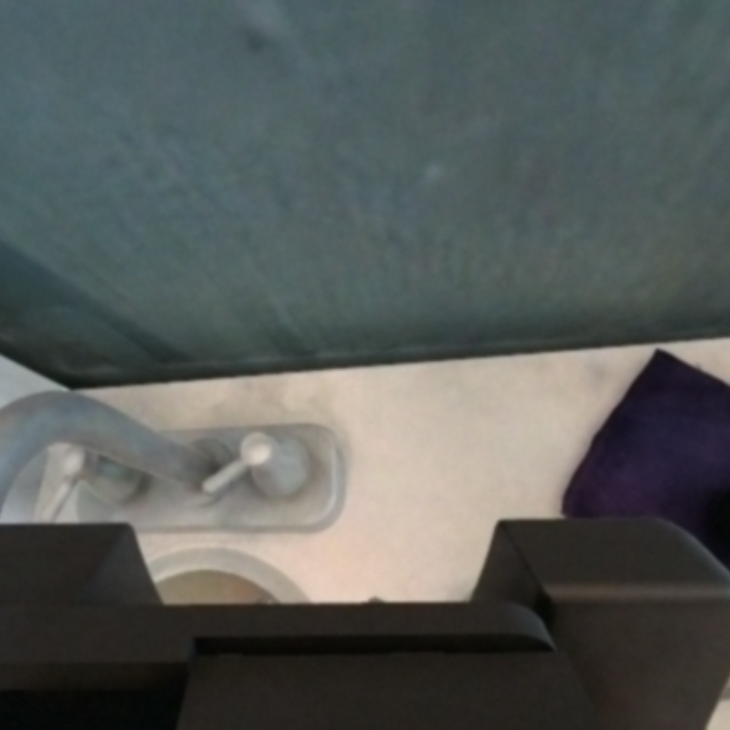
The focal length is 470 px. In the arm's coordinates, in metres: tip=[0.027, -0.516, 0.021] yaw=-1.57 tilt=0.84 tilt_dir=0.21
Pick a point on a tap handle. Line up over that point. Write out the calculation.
Tap handle: at (278, 477)
Where the gripper would land: (365, 597)
Error right in the image ≈ -0.035 m
Error up in the image ≈ 0.055 m
Image right, in the arm's axes = (cos(yaw), sin(yaw)) = (cos(-1.57), sin(-1.57)) = (0.001, -1.000)
Image up, in the arm's axes = (-sin(yaw), cos(yaw)) = (1.000, 0.001)
Move = error right * image right + error up * image up = -0.035 * (0.001, -1.000) + 0.055 * (1.000, 0.001) = (0.055, 0.035) m
Target = tip + move = (0.027, -0.516) + (0.055, 0.035) = (0.082, -0.481) m
Distance to move = sqrt(0.055^2 + 0.035^2) = 0.065 m
Already lined up (within 0.02 m)? 0.065 >= 0.02, so no
